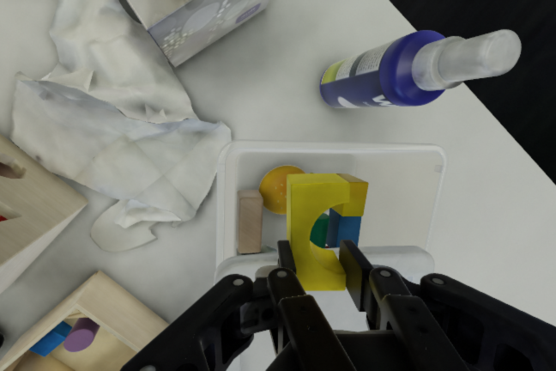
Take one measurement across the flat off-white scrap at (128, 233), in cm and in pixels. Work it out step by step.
Actual size ~ 6.0 cm
Endpoints: (101, 215), (145, 245)
Size in the image = sqrt((145 - 101)**2 + (245 - 215)**2) = 53 px
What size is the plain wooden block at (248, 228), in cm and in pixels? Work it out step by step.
Actual size ~ 7.2 cm
Endpoints: (248, 253), (250, 189)
Size in the image = sqrt((250 - 248)**2 + (253 - 189)**2) = 64 px
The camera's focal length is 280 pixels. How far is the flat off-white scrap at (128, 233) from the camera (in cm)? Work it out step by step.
Distance = focal length * actual size / size in the image = 280 * 6.0 / 53 = 31.7 cm
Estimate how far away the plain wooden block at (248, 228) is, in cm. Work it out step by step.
Distance = focal length * actual size / size in the image = 280 * 7.2 / 64 = 31.5 cm
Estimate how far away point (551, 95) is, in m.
1.232
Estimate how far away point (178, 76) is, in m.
0.294
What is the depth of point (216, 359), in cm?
9.4
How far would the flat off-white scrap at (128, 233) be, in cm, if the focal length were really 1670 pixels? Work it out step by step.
Distance = focal length * actual size / size in the image = 1670 * 6.0 / 53 = 189.1 cm
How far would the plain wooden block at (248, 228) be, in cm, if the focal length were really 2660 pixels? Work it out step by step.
Distance = focal length * actual size / size in the image = 2660 * 7.2 / 64 = 299.2 cm
